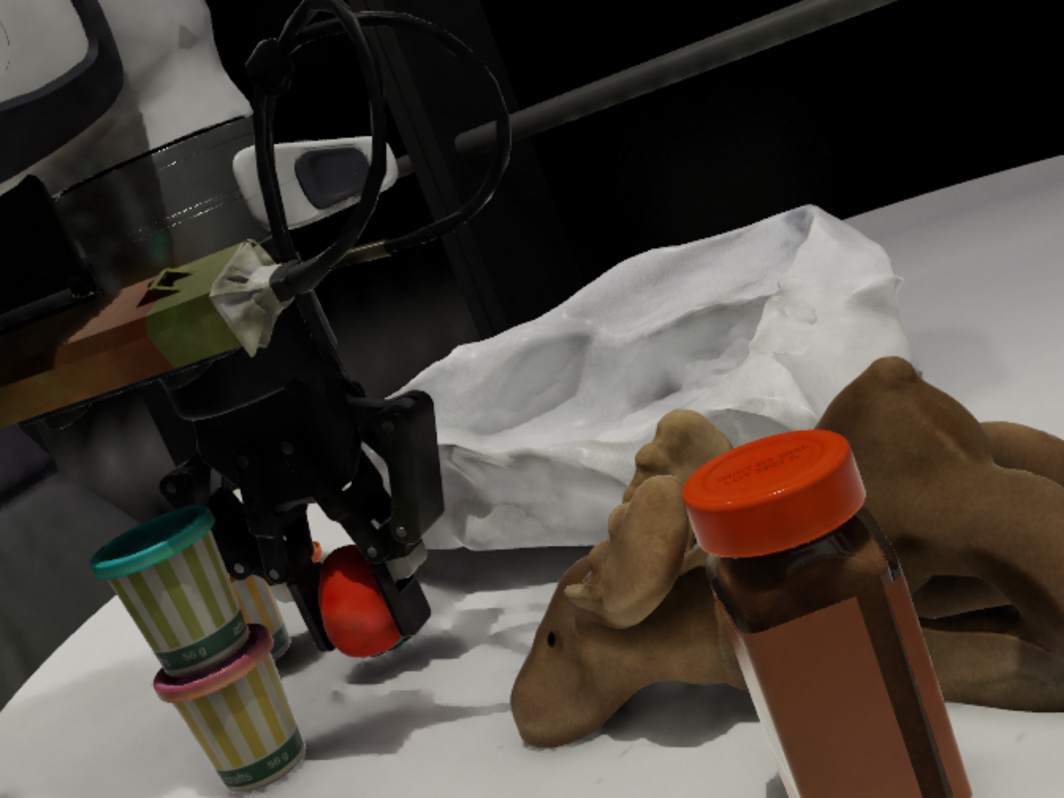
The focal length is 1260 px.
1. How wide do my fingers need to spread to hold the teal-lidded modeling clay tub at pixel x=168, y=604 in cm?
3.9 cm
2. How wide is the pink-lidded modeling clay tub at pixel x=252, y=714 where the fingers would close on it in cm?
3.9 cm
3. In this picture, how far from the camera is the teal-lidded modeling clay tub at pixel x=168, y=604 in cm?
48.6 cm
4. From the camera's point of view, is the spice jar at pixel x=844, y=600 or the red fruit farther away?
the red fruit
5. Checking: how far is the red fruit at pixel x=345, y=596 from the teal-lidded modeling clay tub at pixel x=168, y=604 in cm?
9.2 cm
